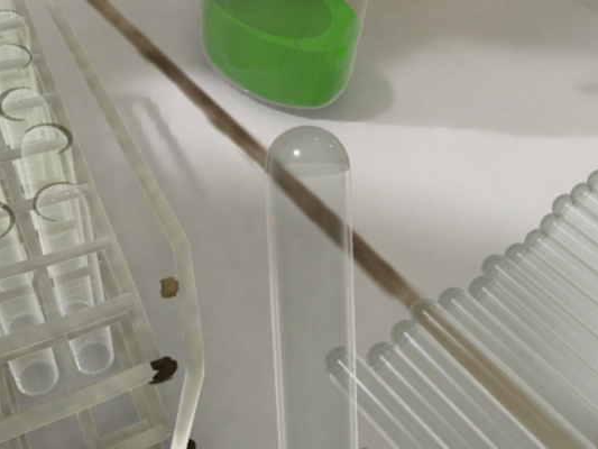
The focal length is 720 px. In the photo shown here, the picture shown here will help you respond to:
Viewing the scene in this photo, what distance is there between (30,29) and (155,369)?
120 millimetres

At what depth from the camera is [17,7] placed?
219 mm

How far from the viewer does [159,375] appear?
14.5 cm

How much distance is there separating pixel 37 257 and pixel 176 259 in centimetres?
3.0

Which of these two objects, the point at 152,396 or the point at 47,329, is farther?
the point at 152,396

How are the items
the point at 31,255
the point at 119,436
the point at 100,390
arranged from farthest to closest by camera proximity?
1. the point at 119,436
2. the point at 31,255
3. the point at 100,390

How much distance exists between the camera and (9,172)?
17.7cm

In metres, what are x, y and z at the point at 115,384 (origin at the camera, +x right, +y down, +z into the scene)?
(-0.036, 0.031, 0.142)

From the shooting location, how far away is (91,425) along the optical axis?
172 millimetres

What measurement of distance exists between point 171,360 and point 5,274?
4.2 cm

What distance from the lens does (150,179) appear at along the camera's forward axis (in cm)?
17.5

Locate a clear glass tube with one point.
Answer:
(320,273)

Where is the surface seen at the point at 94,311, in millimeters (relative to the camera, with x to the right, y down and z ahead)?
(-43, 18, 152)

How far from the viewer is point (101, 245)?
0.538 ft

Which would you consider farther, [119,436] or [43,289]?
[119,436]

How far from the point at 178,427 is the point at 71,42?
111 mm

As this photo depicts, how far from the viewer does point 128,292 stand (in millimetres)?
158

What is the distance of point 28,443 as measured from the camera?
0.199 meters
